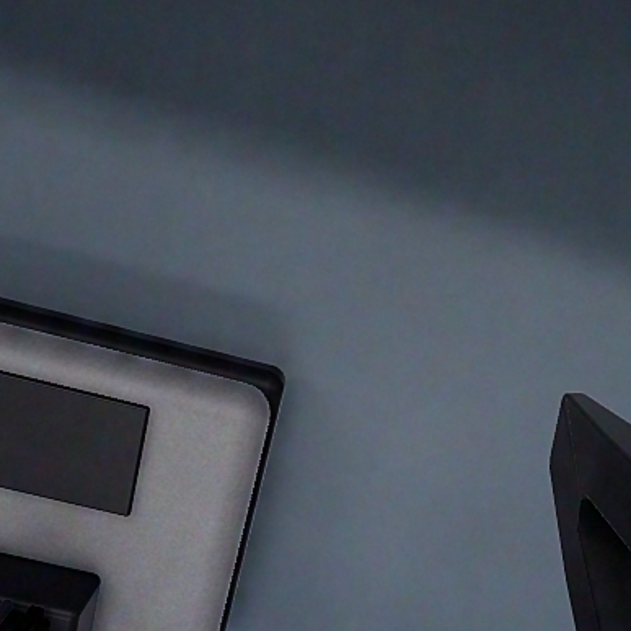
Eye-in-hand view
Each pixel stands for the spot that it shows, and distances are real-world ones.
Query: The spot at (46, 432) to the spot at (170, 454), how far? A rough figure will do. Tell me briefly.
Result: 6 inches or so.
Query: The spot at (101, 325) to the spot at (30, 486), how far? A rough figure will do. Tell me briefly.
Result: 9 inches or so.
Query: The spot at (121, 481) to the spot at (87, 408), how far? A rough figure will do. Tell me briefly.
Result: 4 inches or so.
Query: distance from camera to the spot at (170, 454)? A rough figure will do. Tell me briefly.
Result: Depth: 34 inches.
Query: the depth at the spot at (121, 481)? A rough figure will do. Tell me briefly.
Result: Estimated at 34 inches.
Query: Range to the spot at (46, 432)? A rough figure will do. Tell me briefly.
Result: Around 34 inches.
Query: what depth is the spot at (38, 335) at
A rough figure will do. Tell me briefly.
Result: Roughly 35 inches from the viewpoint.
Query: Where along the depth axis is the spot at (101, 325), counting from the camera? A rough figure will do. Tell me briefly.
Result: Roughly 38 inches.
